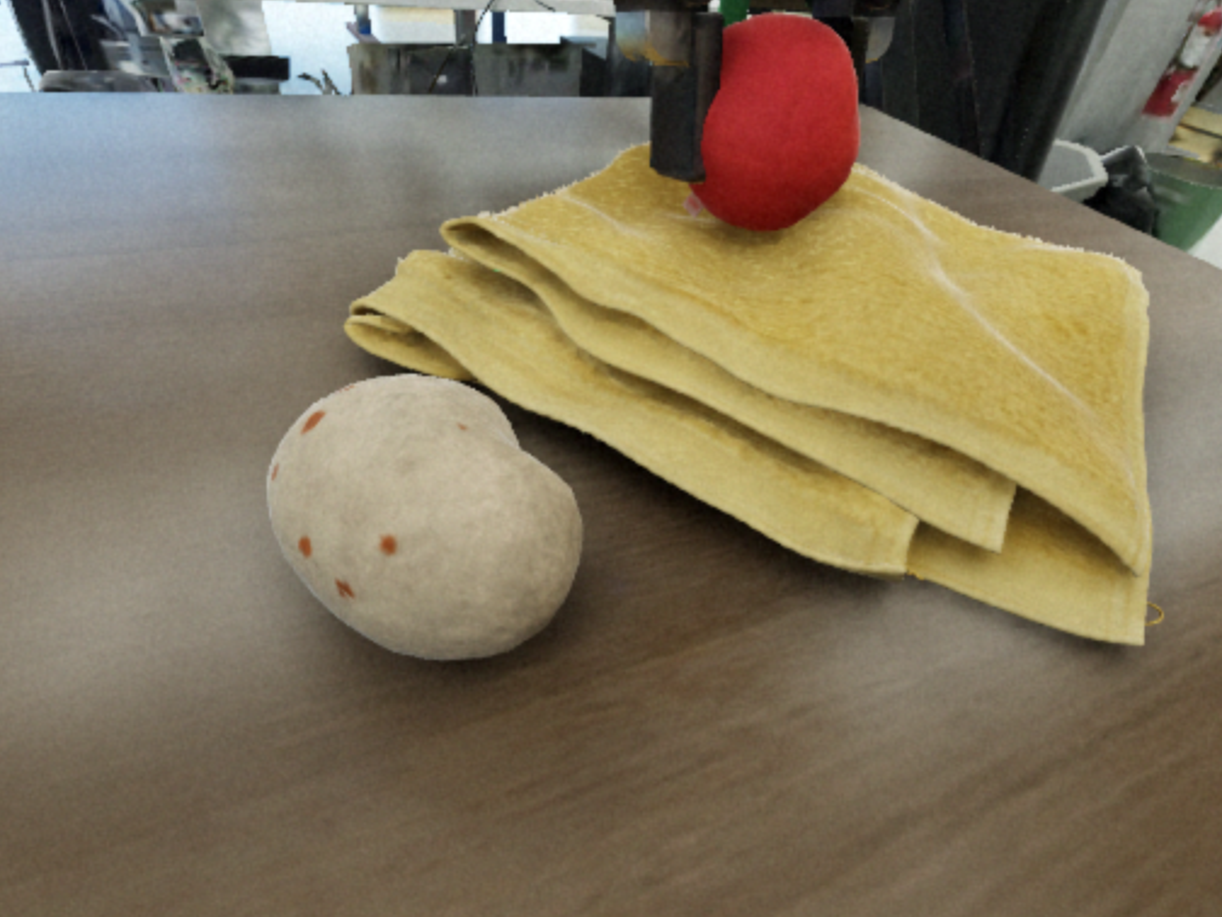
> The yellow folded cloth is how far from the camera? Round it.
6 in
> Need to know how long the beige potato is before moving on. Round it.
2 in
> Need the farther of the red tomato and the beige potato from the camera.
the red tomato
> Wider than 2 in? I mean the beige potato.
no
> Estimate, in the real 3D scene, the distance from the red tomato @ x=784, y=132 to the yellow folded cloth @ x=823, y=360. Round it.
2 in
